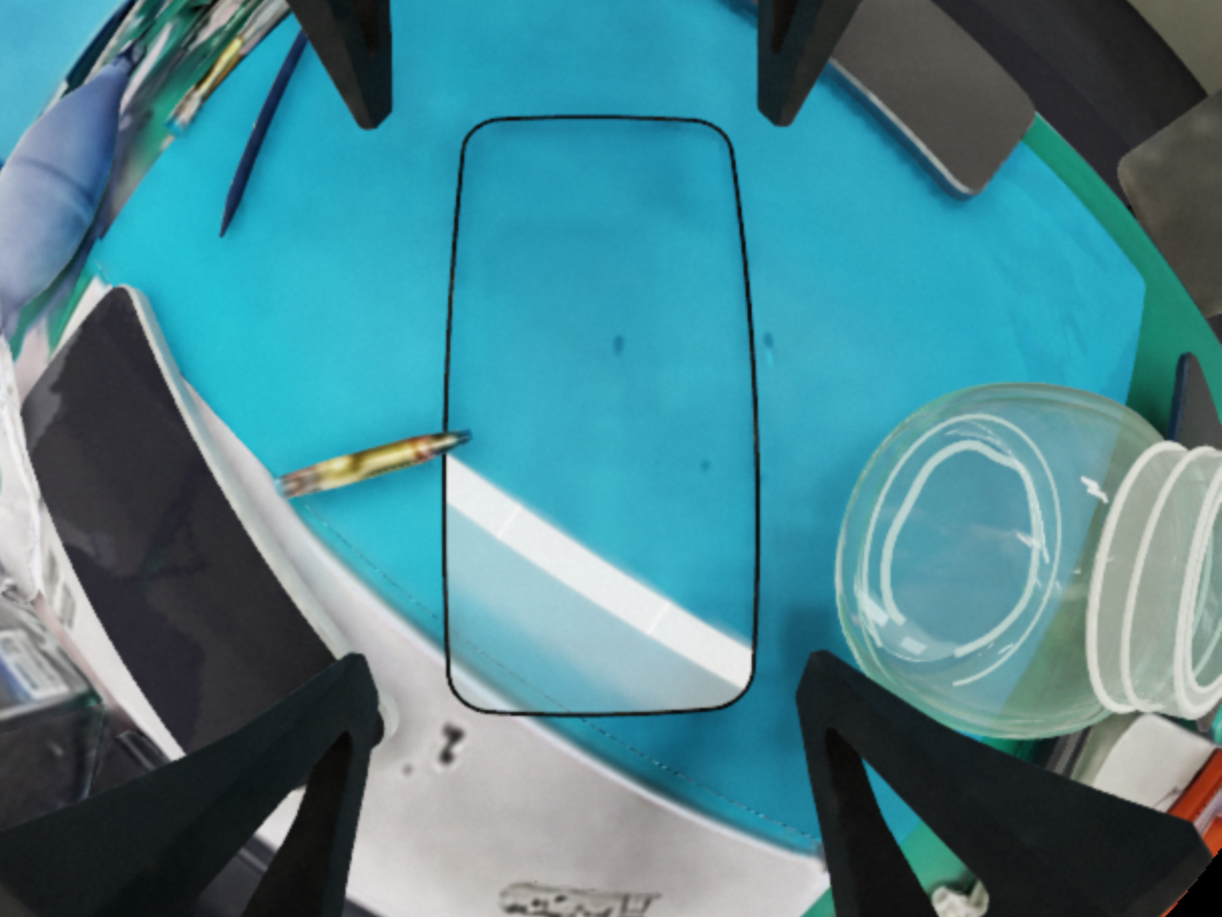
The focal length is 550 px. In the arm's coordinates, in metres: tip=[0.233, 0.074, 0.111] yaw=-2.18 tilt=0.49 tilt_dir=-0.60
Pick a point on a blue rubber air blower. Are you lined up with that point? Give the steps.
Blue rubber air blower: pixel (31, 246)
Where the gripper would land: (587, 649)
Offset right in the picture ≈ -0.174 m
Offset up in the picture ≈ 0.099 m
Picture right, in the arm's axes = (cos(yaw), sin(yaw)) = (cos(-2.18), sin(-2.18)) = (-0.572, -0.820)
Picture up, in the arm's axes = (-sin(yaw), cos(yaw)) = (0.820, -0.572)
Move = offset right × picture right + offset up × picture up = -0.174 × (-0.572, -0.820) + 0.099 × (0.820, -0.572) = (0.181, 0.086) m
New position = tip + move = (0.233, 0.074) + (0.181, 0.086) = (0.414, 0.160) m
Distance to move = √(0.181² + 0.086²) = 0.200 m
Lined up (within 0.02 m)? 0.200 ≥ 0.02, so no
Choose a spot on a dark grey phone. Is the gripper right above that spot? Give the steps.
Dark grey phone: pixel (939, 97)
Where the gripper would land: (587, 649)
Offset right in the picture ≈ 0.110 m
Offset up in the picture ≈ 0.150 m
Picture right, in the arm's axes = (cos(yaw), sin(yaw)) = (cos(-2.18), sin(-2.18)) = (-0.572, -0.820)
Picture up, in the arm's axes = (-sin(yaw), cos(yaw)) = (0.820, -0.572)
Move = offset right × picture right + offset up × picture up = 0.110 × (-0.572, -0.820) + 0.150 × (0.820, -0.572) = (0.060, -0.176) m
New position = tip + move = (0.233, 0.074) + (0.060, -0.176) = (0.293, -0.102) m
Distance to move = √(0.060² + (-0.176)²) = 0.186 m
Lined up (within 0.02 m)? 0.186 ≥ 0.02, so no
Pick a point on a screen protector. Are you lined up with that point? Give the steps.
Screen protector: pixel (630, 501)
Where the gripper would land: (587, 649)
Offset right in the picture ≈ 0.008 m
Offset up in the picture ≈ 0.034 m
Picture right, in the arm's axes = (cos(yaw), sin(yaw)) = (cos(-2.18), sin(-2.18)) = (-0.572, -0.820)
Picture up, in the arm's axes = (-sin(yaw), cos(yaw)) = (0.820, -0.572)
Move = offset right × picture right + offset up × picture up = 0.008 × (-0.572, -0.820) + 0.034 × (0.820, -0.572) = (0.023, -0.026) m
New position = tip + move = (0.233, 0.074) + (0.023, -0.026) = (0.256, 0.048) m
Distance to move = √(0.023² + (-0.026)²) = 0.035 m
Lined up (within 0.02 m)? 0.035 ≥ 0.02, so no
